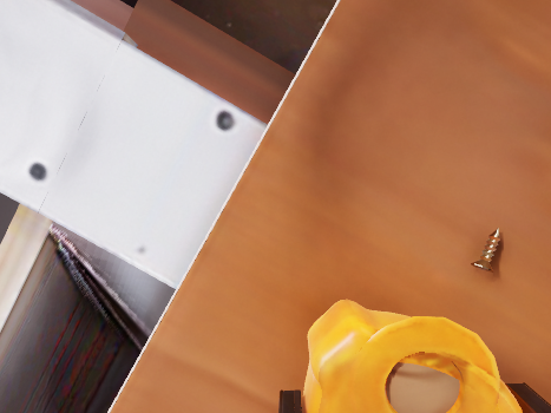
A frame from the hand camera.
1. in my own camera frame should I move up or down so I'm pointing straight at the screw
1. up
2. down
1.
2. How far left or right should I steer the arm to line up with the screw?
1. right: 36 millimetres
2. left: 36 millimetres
1.
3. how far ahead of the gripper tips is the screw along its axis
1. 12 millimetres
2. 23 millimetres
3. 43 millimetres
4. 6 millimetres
2.
